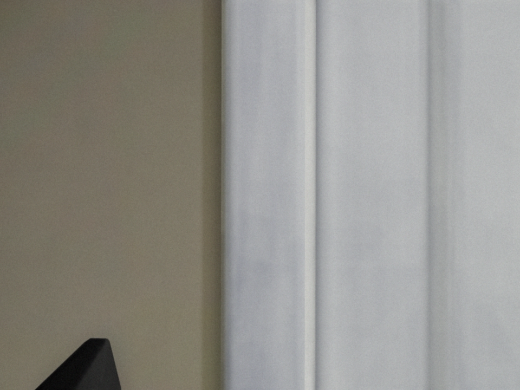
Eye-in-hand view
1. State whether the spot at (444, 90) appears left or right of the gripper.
Right
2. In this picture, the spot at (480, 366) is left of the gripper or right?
Right
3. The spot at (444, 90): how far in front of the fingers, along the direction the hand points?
About 58 mm
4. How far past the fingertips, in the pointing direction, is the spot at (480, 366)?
About 24 mm
